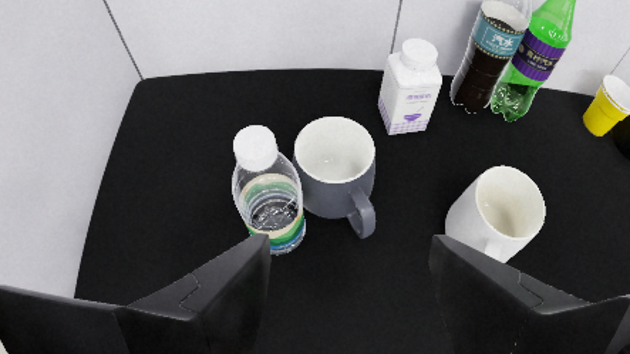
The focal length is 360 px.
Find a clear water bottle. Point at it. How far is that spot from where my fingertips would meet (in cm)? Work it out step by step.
Where the fingertips would meet: pixel (351, 251), depth ≈ 11.1 cm
Clear water bottle: pixel (265, 191), depth ≈ 27.5 cm
Ahead = object depth − fingertip depth = 27.5 − 11.1 = 16.4 cm
Right of the fingertips ≈ -5.2 cm
Down from the fingertips ≈ -2.1 cm
Total distance = √(ahead² + right² + down²) = √(16.4² + (-5.2)² + (-2.1)²) = 17.3 cm
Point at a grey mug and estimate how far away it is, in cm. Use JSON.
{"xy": [337, 149], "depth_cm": 43.3}
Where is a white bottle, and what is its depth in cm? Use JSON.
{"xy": [414, 67], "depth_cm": 37.4}
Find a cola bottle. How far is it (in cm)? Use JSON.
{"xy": [471, 83], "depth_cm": 43.9}
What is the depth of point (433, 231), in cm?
41.0
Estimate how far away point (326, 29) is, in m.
0.461
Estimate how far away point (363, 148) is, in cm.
39.9
